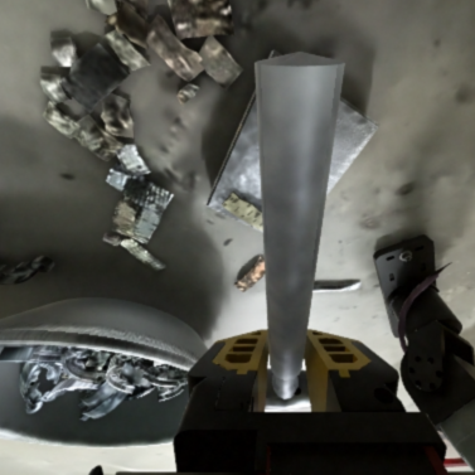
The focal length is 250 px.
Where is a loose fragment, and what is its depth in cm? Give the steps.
Pixel: (214, 56)
Opposite edges: (206, 72), (228, 52)
Apparent size = sqrt((228 - 206)**2 + (72 - 52)**2) = 30 px
Physical size ~ 2.1 cm
Depth = focal length * physical size / apparent size = 250 * 2.1 / 30 = 17.5 cm
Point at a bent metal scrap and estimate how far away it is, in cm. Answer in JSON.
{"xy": [20, 355], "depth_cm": 30.8}
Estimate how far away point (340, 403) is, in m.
0.08
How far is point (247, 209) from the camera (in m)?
0.22
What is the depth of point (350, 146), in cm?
19.7
